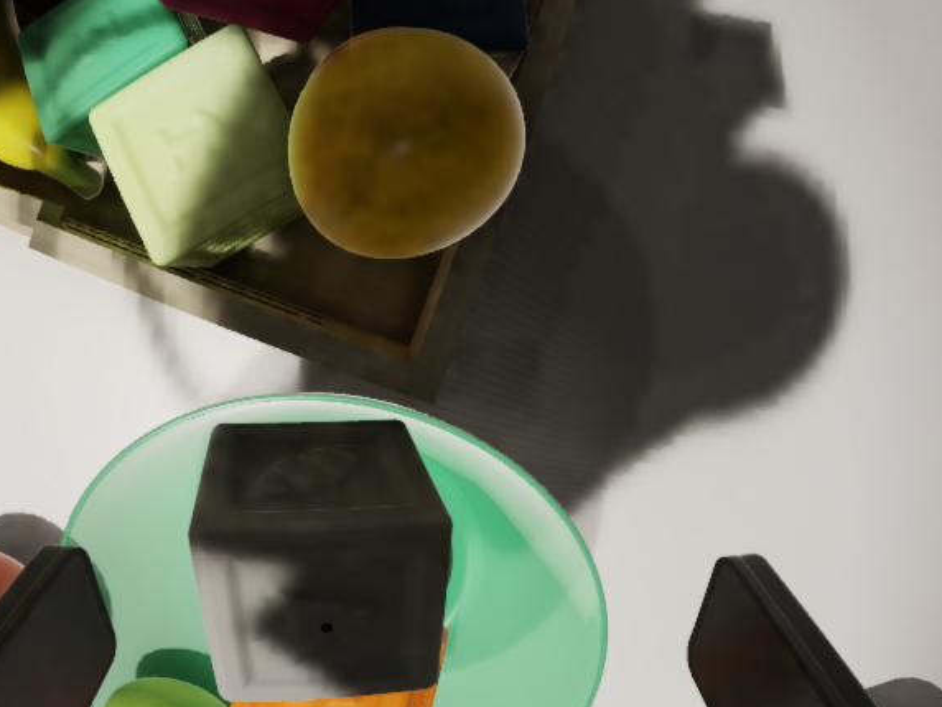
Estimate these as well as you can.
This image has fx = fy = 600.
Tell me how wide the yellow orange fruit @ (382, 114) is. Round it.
About 5 cm

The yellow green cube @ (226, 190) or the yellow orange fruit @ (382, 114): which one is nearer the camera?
The yellow orange fruit

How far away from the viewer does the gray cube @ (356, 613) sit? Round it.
About 12 cm

